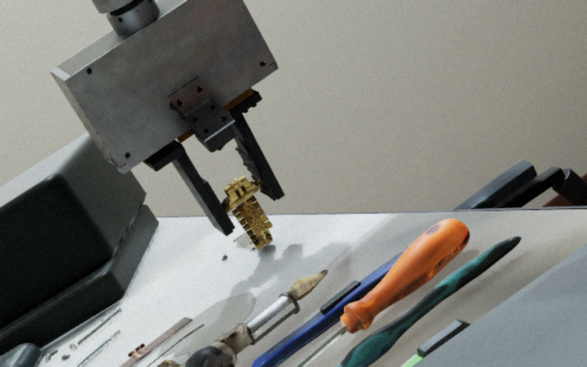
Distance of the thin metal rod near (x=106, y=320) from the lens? 111.3 cm
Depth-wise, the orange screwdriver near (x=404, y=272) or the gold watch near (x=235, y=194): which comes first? The orange screwdriver
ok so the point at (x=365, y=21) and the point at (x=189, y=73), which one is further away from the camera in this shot The point at (x=365, y=21)
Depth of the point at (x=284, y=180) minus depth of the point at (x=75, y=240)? 160.4 cm
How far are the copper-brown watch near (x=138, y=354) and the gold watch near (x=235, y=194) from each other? 14.0 cm
